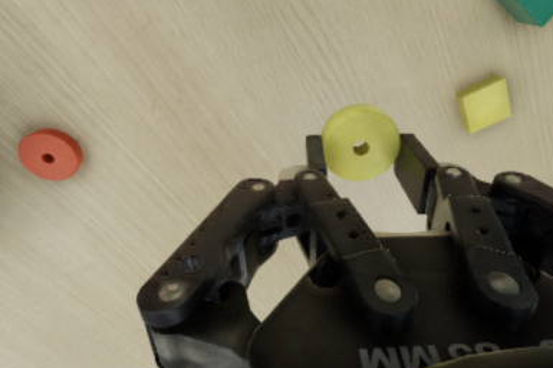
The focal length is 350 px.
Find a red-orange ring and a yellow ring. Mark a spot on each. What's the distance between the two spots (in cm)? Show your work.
Red-orange ring: pixel (61, 161), depth: about 24.1 cm
Yellow ring: pixel (381, 132), depth: about 15.8 cm
Offset across the image: about 20.2 cm
Depth offset = 24.1 - 15.8 = 8.3 cm
Distance = sqrt(offset across the image^2 + depth offset^2) = sqrt(20.2^2 + 8.3^2) = 21.8 cm
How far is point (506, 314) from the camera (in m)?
0.070
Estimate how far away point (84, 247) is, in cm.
29.1
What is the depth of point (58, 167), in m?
0.243
